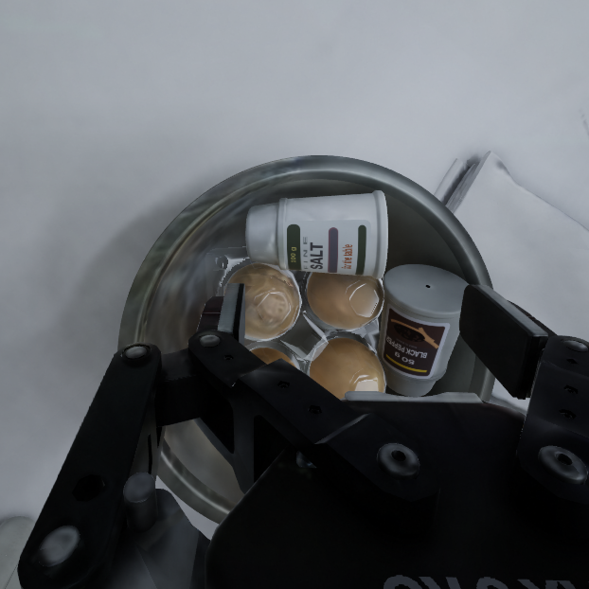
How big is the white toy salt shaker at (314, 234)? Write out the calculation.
True size ≈ 6.8 cm
Opposite edges: (245, 234), (388, 234)
Apparent size = 388 - 245 = 143 px
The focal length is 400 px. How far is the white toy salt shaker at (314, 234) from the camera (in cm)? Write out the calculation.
Depth = focal length · true size / apparent size = 400 · 6.8 / 143 = 19.0 cm
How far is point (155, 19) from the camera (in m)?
0.253
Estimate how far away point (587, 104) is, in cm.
29.7
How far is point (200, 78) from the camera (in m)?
0.260
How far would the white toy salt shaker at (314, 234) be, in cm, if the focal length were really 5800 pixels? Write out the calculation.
Depth = focal length · true size / apparent size = 5800 · 6.8 / 143 = 275.8 cm
